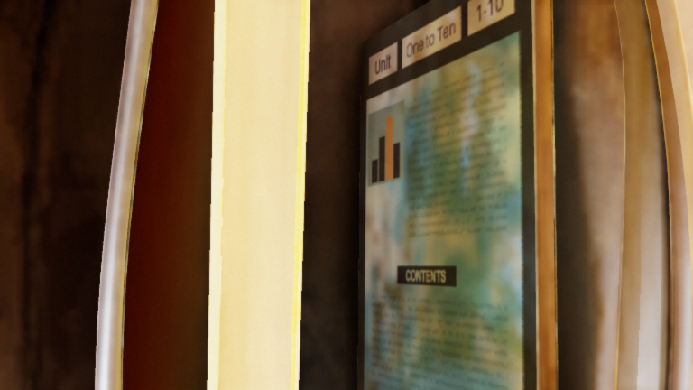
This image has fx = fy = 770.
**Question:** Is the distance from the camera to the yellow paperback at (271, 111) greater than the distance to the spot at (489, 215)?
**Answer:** no

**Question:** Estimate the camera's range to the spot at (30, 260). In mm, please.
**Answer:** 311 mm or so.

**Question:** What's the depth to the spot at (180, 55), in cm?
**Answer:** It's about 17.0 cm away.

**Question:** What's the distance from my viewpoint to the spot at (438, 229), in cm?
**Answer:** Around 25.4 cm.

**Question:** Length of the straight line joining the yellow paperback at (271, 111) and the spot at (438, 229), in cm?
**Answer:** About 19.2 cm, straight-line.

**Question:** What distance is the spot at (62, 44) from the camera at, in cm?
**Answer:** The depth is 31.4 cm.

